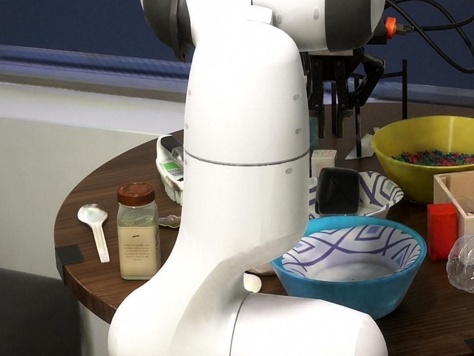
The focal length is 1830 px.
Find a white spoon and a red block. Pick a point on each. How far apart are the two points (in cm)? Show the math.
White spoon: pixel (89, 212), depth: about 228.2 cm
Red block: pixel (436, 240), depth: about 211.2 cm
Difference across the image: about 41.2 cm
Depth difference = 228.2 - 211.2 = 17.0 cm
Distance = sqrt(difference across the image^2 + depth difference^2) = sqrt(41.2^2 + 17.0^2) = 44.6 cm
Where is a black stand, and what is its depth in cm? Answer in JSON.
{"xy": [404, 100], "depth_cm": 246.4}
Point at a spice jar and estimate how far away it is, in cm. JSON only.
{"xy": [136, 250], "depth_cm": 209.4}
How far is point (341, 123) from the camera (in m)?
2.19
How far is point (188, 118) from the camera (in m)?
1.57
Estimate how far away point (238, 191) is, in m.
1.55
